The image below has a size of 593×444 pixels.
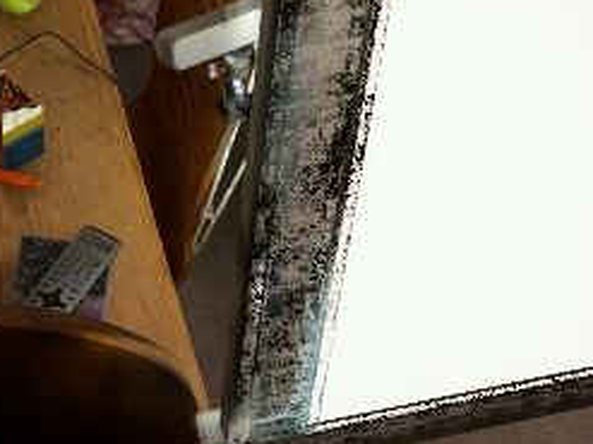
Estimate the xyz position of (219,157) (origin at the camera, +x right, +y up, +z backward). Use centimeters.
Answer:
(-9.6, 8.1, -290.4)

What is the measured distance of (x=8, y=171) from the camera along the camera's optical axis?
2801mm

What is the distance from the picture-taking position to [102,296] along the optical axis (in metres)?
2.64

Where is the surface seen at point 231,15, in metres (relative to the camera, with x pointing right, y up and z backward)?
(-0.066, 0.210, -2.355)

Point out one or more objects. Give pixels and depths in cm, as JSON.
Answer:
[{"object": "thick book", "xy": [27, 265], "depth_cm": 265.2}, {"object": "silver remote control", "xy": [80, 274], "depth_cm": 263.5}]

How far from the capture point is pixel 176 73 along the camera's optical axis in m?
3.16

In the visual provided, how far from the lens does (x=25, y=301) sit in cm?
260.1

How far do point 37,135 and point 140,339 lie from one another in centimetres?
45.8

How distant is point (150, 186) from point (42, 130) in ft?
1.51

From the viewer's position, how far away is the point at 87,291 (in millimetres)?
2628

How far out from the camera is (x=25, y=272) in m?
2.65

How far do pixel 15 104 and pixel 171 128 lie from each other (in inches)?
18.94

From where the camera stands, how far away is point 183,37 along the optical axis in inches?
92.07

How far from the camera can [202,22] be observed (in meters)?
2.35
